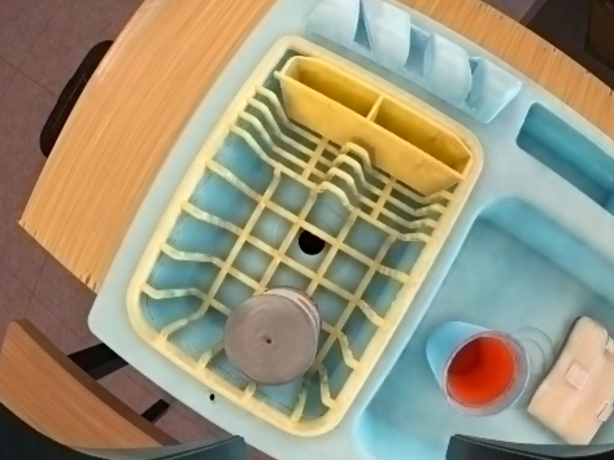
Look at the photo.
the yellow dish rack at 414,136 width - 13.2 centimeters.
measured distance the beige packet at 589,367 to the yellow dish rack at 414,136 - 20.6 centimeters.
